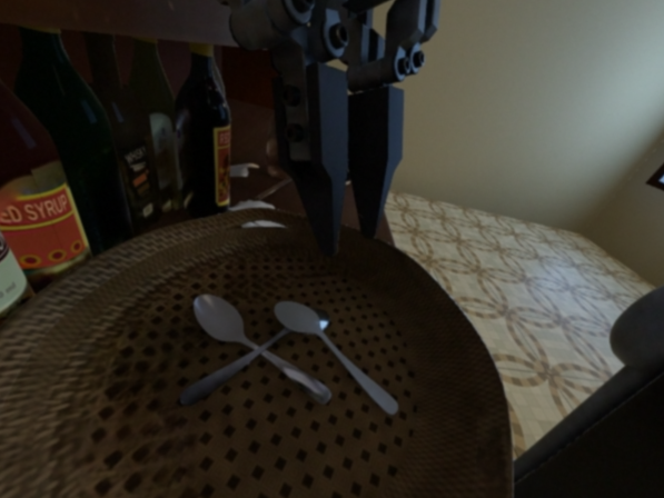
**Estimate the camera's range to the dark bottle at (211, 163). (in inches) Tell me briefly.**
The camera is 17.9 inches from the dark bottle at (211, 163).

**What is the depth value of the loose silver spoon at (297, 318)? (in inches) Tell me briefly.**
13.2 inches from the camera.

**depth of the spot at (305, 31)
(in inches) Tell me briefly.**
The camera is 2.9 inches from the spot at (305, 31).

